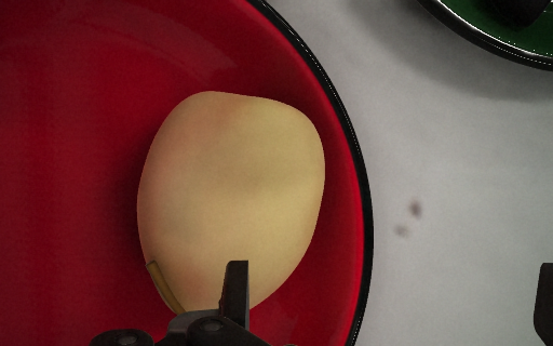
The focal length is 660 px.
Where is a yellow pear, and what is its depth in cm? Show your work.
Location: (190, 187)
Edge pixels: (137, 194), (317, 220)
Size in the image = sqrt((317 - 137)^2 + (220 - 194)^2) = 182 px
Real size: about 6.8 cm
Distance = focal length * real size / size in the image = 660 * 6.8 / 182 = 24.7 cm
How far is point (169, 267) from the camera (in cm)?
23.8
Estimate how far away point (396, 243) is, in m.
0.305
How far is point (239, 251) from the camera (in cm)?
23.1
